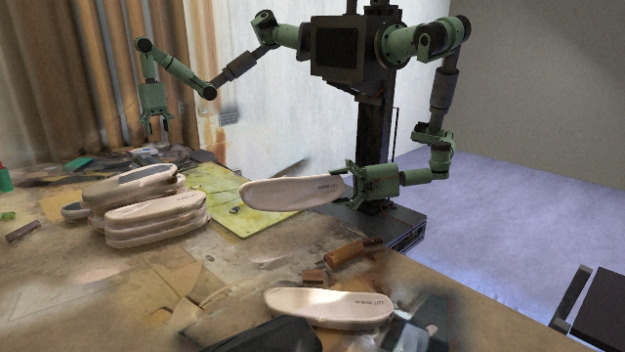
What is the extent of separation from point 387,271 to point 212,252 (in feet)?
1.492

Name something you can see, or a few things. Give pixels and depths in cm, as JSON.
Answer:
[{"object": "orange-brown cylinder", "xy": [335, 262], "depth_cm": 85.6}]

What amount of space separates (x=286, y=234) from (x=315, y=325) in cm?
35.6

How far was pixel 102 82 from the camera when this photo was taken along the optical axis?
5.294 feet

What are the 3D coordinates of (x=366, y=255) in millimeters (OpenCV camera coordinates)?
(143, 209, 931)

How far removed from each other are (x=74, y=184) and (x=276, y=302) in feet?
3.392

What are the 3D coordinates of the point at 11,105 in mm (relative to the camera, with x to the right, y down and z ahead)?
(-1205, -283, 1414)

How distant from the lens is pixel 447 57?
3.651 feet

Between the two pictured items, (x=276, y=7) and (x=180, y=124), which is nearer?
(x=180, y=124)

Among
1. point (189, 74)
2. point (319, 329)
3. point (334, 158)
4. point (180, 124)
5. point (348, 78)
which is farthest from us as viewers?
point (334, 158)

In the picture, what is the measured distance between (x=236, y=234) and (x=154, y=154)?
0.832m

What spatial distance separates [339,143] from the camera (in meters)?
2.932

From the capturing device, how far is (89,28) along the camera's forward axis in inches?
59.97

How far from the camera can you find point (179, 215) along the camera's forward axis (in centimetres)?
98.7

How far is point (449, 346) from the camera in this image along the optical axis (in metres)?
0.667

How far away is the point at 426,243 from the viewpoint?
216.8cm

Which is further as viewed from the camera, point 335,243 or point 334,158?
point 334,158

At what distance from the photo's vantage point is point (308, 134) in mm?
2645
